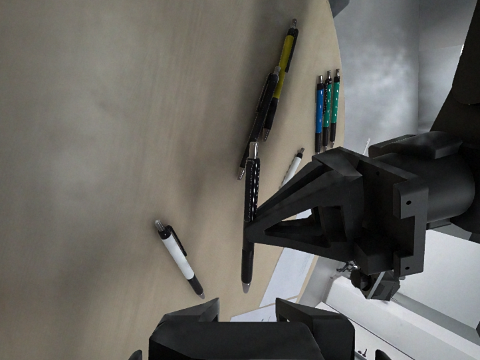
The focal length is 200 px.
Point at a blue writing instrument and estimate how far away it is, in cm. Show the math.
Position in the image: (318, 112)
Edges: (319, 152), (321, 75)
Apparent size = sqrt((321 - 319)**2 + (152 - 75)**2) = 77 px
True size ~ 12.6 cm
Distance = focal length * true size / apparent size = 200 * 12.6 / 77 = 32.7 cm
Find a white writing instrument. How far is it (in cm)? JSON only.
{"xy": [194, 281], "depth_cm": 24.4}
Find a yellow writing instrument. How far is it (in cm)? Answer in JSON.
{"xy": [270, 115], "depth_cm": 25.6}
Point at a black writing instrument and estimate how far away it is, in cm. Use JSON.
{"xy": [252, 192], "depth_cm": 15.0}
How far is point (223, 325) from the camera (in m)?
0.09
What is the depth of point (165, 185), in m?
0.19
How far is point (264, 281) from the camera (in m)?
0.41
